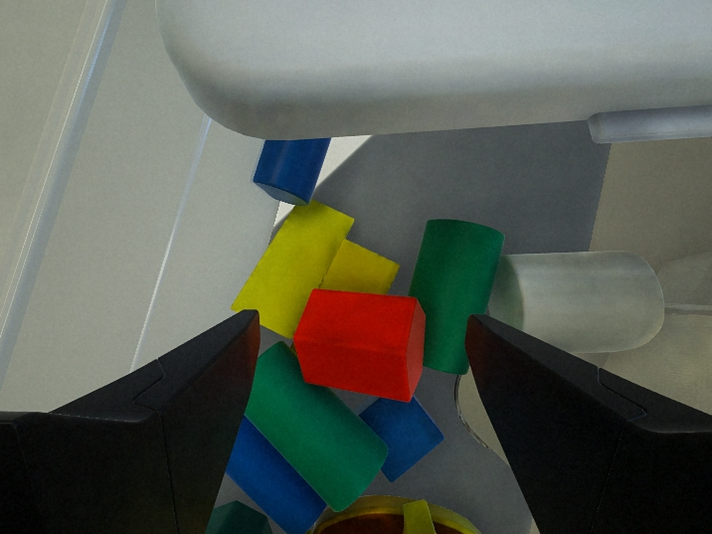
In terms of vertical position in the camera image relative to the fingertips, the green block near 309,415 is further down.
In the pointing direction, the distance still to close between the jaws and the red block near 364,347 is 0.7 inches.
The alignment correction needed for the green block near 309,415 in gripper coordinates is 0.7 inches to the left and 1.9 inches down.
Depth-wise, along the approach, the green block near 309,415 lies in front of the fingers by 0.9 inches.
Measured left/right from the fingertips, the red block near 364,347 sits 0.1 inches to the right.
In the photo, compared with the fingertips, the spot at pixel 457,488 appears lower.
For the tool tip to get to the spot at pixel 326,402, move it 0.4 inches to the left, 1.9 inches down and 1.2 inches forward.
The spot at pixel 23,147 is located 8.4 inches from the end effector's fingertips.
